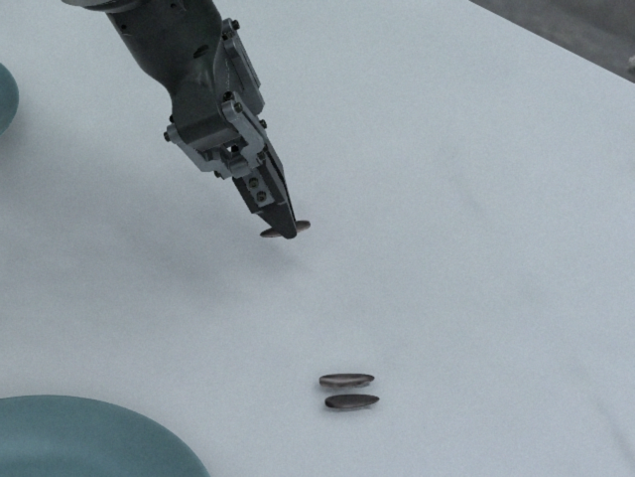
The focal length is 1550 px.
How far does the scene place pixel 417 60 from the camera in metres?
1.091

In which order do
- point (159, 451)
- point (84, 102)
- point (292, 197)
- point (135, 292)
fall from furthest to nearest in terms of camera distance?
point (84, 102), point (292, 197), point (135, 292), point (159, 451)

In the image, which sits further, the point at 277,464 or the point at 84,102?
the point at 84,102

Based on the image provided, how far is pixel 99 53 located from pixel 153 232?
21.7cm

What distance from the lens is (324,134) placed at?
3.323 ft

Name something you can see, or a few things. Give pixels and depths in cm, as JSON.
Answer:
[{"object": "sunflower seed", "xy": [355, 379], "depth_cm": 81.6}]

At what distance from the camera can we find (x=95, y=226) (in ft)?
3.048

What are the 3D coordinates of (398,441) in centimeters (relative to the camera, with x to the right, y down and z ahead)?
(4.1, 10.3, 78.6)

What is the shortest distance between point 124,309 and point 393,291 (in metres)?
0.153

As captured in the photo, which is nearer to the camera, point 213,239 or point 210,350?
point 210,350

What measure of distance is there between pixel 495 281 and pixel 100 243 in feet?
0.764

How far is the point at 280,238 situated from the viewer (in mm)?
921

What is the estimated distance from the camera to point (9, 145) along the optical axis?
3.271 ft

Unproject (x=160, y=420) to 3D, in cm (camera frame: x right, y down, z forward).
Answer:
(-8.1, 9.4, 79.6)

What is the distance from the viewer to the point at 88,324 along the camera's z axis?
85.6cm

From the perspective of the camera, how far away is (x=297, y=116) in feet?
3.378

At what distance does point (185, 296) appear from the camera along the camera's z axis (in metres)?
0.877

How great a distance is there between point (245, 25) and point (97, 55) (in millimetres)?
112
